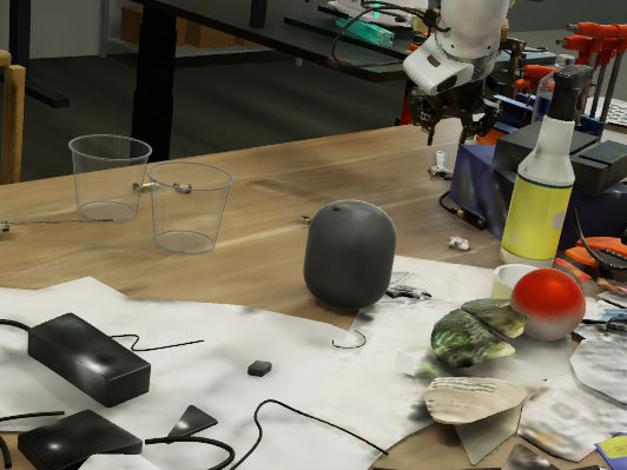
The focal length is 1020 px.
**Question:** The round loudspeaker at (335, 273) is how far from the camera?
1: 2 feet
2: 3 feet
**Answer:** 2

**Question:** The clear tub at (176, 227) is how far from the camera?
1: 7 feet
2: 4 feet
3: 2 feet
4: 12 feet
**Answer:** 2

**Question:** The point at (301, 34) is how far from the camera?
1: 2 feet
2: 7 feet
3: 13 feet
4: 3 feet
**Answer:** 2

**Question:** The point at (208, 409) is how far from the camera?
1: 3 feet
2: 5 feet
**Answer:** 1

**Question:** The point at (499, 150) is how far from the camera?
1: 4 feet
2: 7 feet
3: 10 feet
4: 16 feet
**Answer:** 1

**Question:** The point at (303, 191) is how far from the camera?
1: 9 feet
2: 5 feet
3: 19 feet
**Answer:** 2

